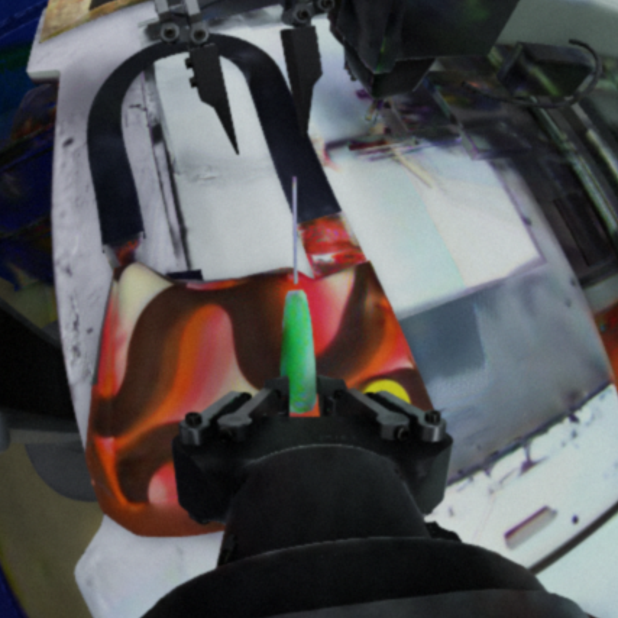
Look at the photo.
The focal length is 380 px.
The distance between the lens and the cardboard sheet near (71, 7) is 19.6 inches.
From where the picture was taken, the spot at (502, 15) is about 8.7 inches away.
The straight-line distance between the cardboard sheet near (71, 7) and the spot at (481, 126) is 32.1 inches.
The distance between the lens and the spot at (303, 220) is 15.0 inches.
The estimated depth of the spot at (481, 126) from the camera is 16.3 inches.
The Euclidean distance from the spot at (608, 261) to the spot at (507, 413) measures 10.9 inches.
